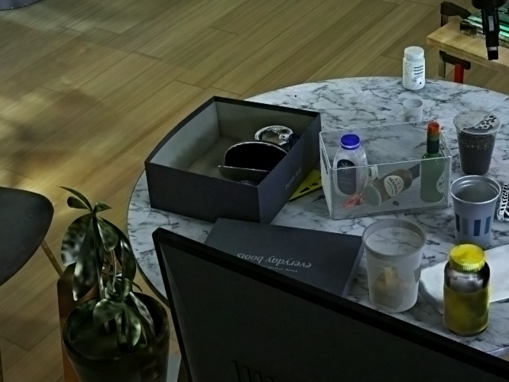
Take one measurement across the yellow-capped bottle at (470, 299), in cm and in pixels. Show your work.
Physical size ≈ 7.9 cm
Opposite edges: (443, 299), (488, 299)
Apparent size = 488 − 443 = 45 px
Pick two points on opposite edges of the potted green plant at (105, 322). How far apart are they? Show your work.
Physical size ≈ 18.2 cm
Opposite edges: (64, 323), (169, 321)
Apparent size = √((169 − 64)² + (323 − 321)²) = 105 px
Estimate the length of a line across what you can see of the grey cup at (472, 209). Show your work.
Physical size ≈ 7.9 cm
Opposite edges: (453, 206), (494, 214)
Apparent size = √((494 − 453)² + (214 − 206)²) = 42 px
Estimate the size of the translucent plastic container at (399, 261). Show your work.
Physical size ≈ 17.3 cm
Opposite edges: (393, 218), (393, 312)
Apparent size = 312 − 218 = 94 px
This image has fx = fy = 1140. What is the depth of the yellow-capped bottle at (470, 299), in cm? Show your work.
Depth = focal length × physical size ÷ apparent size = 1140 × 7.9 ÷ 45 = 200.1 cm
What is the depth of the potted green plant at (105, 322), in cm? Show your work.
Depth = focal length × physical size ÷ apparent size = 1140 × 18.2 ÷ 105 = 197.6 cm
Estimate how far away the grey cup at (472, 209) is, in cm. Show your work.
Depth = focal length × physical size ÷ apparent size = 1140 × 7.9 ÷ 42 = 214.4 cm
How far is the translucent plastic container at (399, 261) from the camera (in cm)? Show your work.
Depth = focal length × physical size ÷ apparent size = 1140 × 17.3 ÷ 94 = 209.8 cm
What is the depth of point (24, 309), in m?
3.34
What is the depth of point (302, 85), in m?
2.85
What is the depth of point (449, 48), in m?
2.84
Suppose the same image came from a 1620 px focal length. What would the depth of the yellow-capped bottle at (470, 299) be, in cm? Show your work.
Depth = focal length × physical size ÷ apparent size = 1620 × 7.9 ÷ 45 = 284.4 cm
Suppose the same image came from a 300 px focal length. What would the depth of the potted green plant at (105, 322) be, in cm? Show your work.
Depth = focal length × physical size ÷ apparent size = 300 × 18.2 ÷ 105 = 52.0 cm
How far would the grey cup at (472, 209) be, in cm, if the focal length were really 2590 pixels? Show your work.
Depth = focal length × physical size ÷ apparent size = 2590 × 7.9 ÷ 42 = 487.2 cm
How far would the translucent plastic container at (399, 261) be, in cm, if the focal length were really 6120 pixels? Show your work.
Depth = focal length × physical size ÷ apparent size = 6120 × 17.3 ÷ 94 = 1126.3 cm
